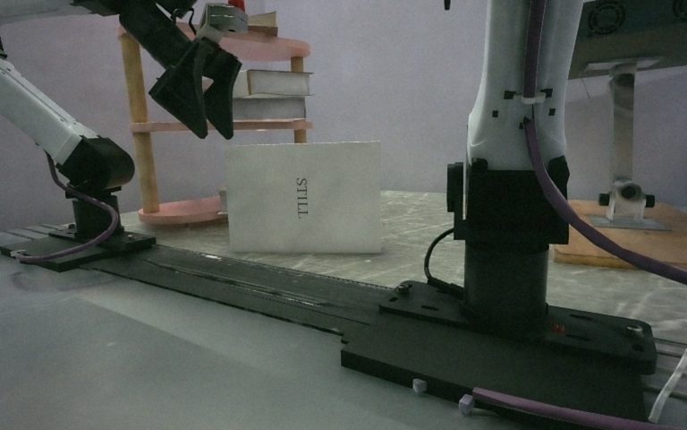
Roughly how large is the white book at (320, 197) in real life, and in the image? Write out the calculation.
Actual size ≈ 22.1 cm
Edges: (227, 199), (380, 197)
Size in pixels = sqrt((380 - 227)^2 + (199 - 197)^2) = 153 px
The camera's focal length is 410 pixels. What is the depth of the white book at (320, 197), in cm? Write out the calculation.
Depth = focal length * actual size / size in pixels = 410 * 22.1 / 153 = 59.2 cm
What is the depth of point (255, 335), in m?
0.348
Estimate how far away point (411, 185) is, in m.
1.175
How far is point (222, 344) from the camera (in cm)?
33.5
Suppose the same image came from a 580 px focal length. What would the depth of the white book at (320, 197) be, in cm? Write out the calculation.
Depth = focal length * actual size / size in pixels = 580 * 22.1 / 153 = 83.8 cm
